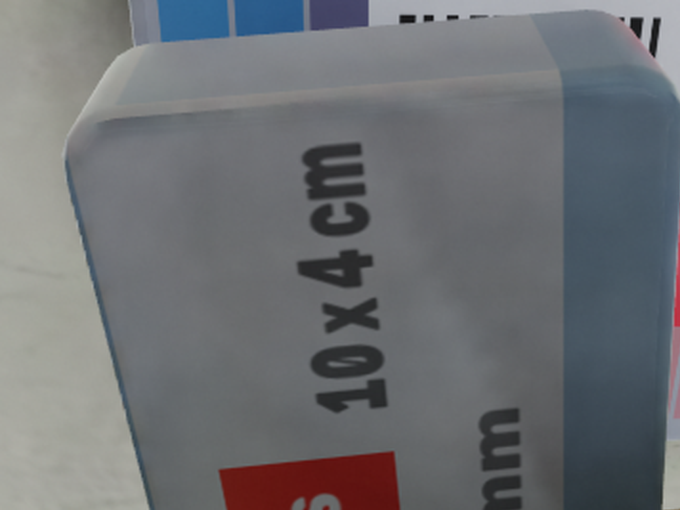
Q: Estimate how far from the lens the spot at 440,281 is. Answer in millimetres.
A: ~65 mm
Q: The spot at 619,403 is how far from the spot at 167,216 in millimetres?
A: ~33 mm
Q: What is the depth value of the spot at 619,403 in millimetres?
A: ~70 mm
Q: What's the depth of the spot at 482,360 in this frame in millimetres?
A: ~68 mm
Q: The spot at 167,216 — depth in millimetres?
A: ~62 mm
Q: How far away from the viewer does the spot at 516,138 sit in millimetres?
A: ~59 mm
